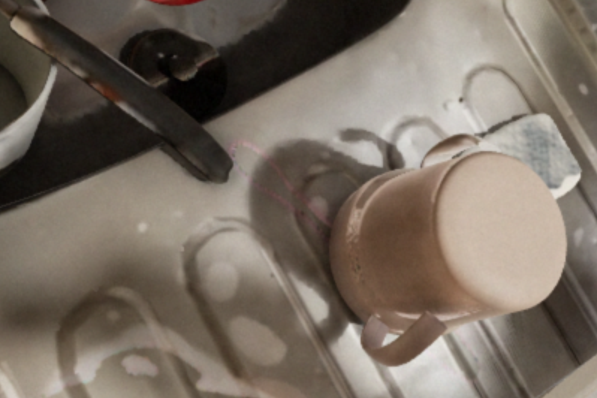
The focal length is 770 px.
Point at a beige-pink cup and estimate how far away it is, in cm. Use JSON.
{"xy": [482, 252], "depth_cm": 30.8}
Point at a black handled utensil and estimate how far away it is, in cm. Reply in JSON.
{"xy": [118, 78], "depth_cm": 35.8}
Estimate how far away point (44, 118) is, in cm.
45.6
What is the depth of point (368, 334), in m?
0.36
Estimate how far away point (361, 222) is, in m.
0.36
